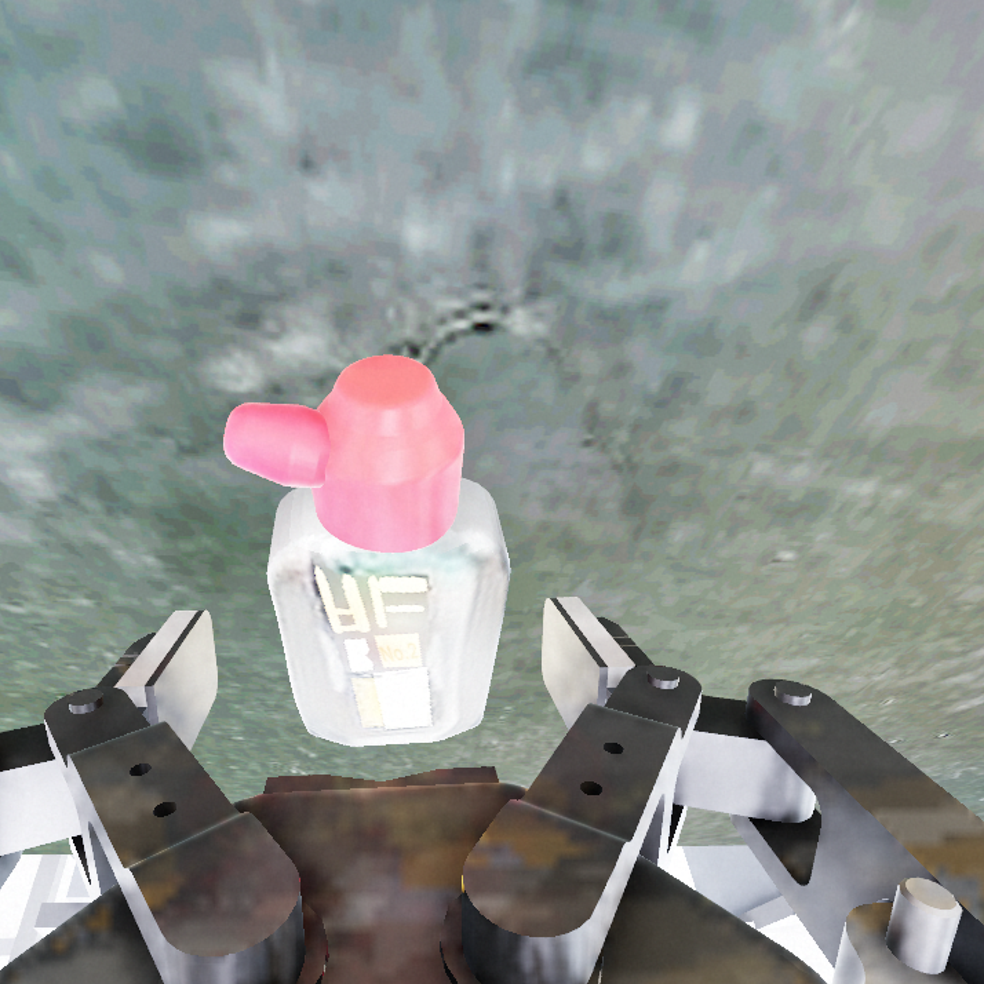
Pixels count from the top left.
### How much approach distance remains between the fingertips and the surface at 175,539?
approximately 0.011 m

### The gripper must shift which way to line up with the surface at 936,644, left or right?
right

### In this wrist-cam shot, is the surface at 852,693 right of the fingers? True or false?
true

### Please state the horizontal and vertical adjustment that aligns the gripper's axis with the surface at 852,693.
right 0.172 m, then down 0.054 m

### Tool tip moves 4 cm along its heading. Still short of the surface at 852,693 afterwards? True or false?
true

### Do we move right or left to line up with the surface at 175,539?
left

